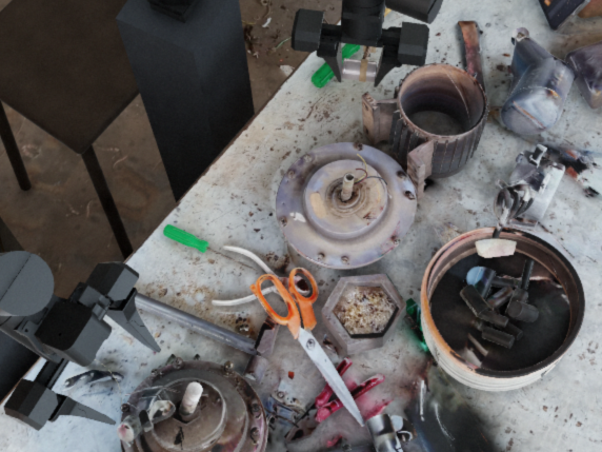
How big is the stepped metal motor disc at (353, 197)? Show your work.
Actual span ≈ 19.5 cm
Opposite edges: (288, 242), (400, 167)
Span in the image = √((400 - 288)² + (242 - 167)²) = 135 px
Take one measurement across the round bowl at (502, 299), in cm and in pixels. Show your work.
Actual span ≈ 21.9 cm
Opposite edges: (445, 370), (549, 243)
Span in the image = √((549 - 445)² + (370 - 243)²) = 164 px
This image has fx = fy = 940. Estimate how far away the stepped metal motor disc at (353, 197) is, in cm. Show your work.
Depth = focal length × actual span / span in the image = 940 × 19.5 / 135 = 135.8 cm
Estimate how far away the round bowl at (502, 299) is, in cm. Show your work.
Depth = focal length × actual span / span in the image = 940 × 21.9 / 164 = 125.5 cm
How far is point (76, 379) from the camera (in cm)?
128.2
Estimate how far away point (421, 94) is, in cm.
138.0
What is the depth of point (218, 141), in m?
1.723
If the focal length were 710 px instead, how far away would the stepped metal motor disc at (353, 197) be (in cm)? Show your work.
Depth = focal length × actual span / span in the image = 710 × 19.5 / 135 = 102.6 cm
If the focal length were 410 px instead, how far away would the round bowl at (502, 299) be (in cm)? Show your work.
Depth = focal length × actual span / span in the image = 410 × 21.9 / 164 = 54.8 cm
